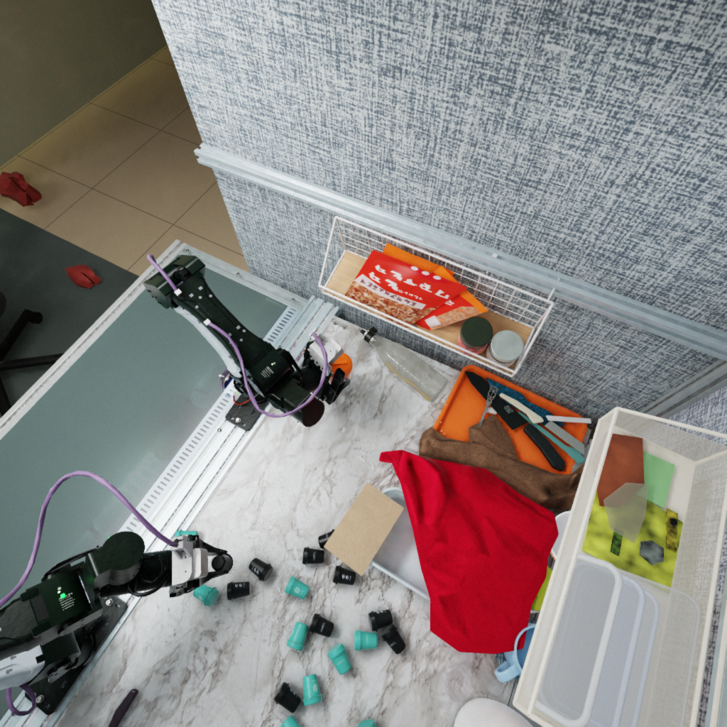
Query: Estimate how far from the lens the green card at pixel (657,482) is. Use centimeters.
Result: 64.0 centimetres
Query: How much distance separates the camera from the point at (303,39)? Use centimeters.
Result: 63.2 centimetres
Query: How far do you reckon the point at (568,480) is from the red cloth at pixel (505,570)? Use centimeters.
Result: 24.8 centimetres
